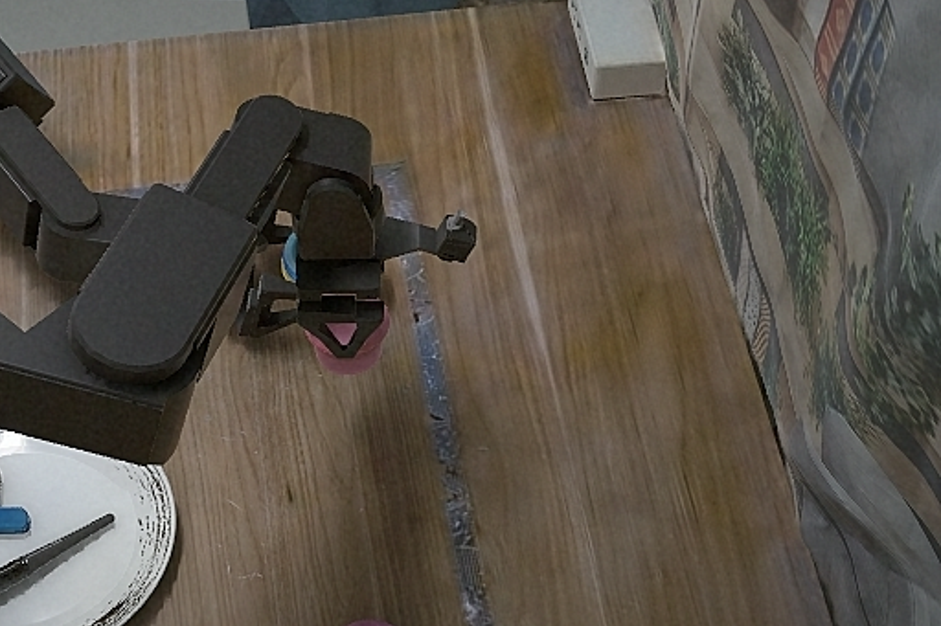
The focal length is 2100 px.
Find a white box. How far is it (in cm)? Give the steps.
Location: (612, 24)
Edges: (577, 43), (657, 22)
Size in pixels = sqrt((657 - 577)^2 + (43 - 22)^2) = 83 px
Actual size: about 7.9 cm
Depth = focal length * actual size / size in pixels = 2100 * 7.9 / 83 = 199.9 cm
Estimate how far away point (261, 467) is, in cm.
176.5
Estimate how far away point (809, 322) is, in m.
1.515
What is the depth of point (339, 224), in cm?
156.9
